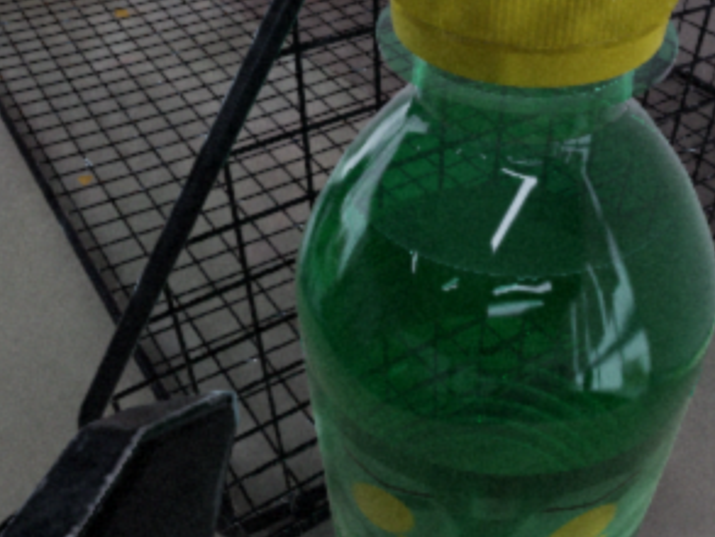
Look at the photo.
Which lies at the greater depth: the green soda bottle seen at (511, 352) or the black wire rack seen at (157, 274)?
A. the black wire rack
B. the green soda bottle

A

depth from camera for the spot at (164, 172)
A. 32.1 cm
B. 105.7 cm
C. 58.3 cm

A

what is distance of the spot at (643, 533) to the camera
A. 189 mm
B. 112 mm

A

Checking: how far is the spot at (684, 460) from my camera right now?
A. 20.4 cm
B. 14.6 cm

A

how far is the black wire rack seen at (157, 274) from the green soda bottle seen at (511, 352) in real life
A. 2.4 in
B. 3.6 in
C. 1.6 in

A

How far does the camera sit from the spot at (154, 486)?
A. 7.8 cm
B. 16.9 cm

A

